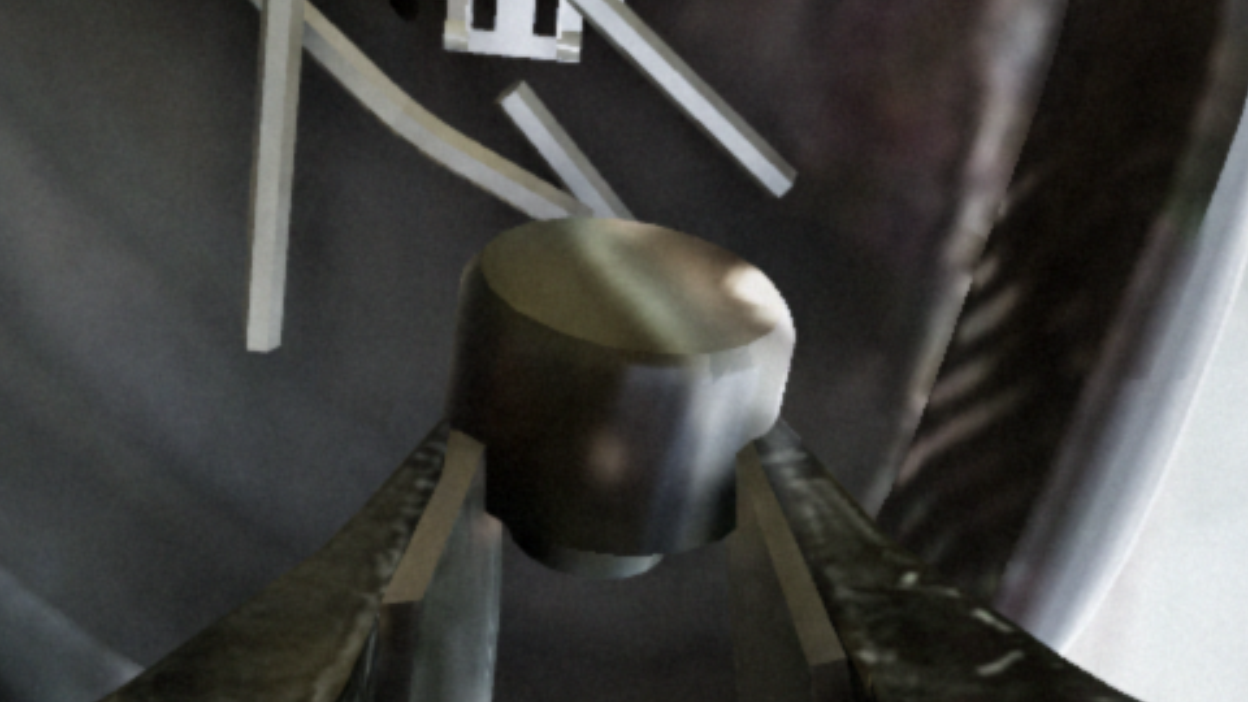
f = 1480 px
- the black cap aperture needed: 1.2 inches
